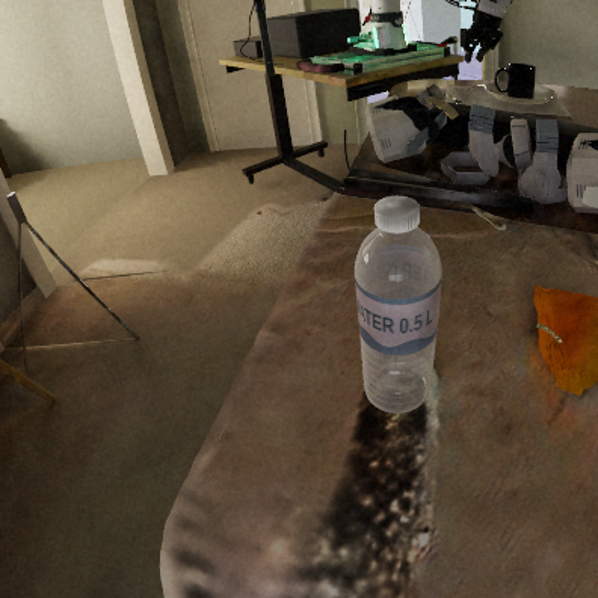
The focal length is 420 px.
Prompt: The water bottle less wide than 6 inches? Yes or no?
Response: Yes

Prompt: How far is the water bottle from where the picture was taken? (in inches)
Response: ~10.4 inches

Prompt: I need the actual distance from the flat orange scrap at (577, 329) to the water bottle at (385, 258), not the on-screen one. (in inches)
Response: ~10.1 inches

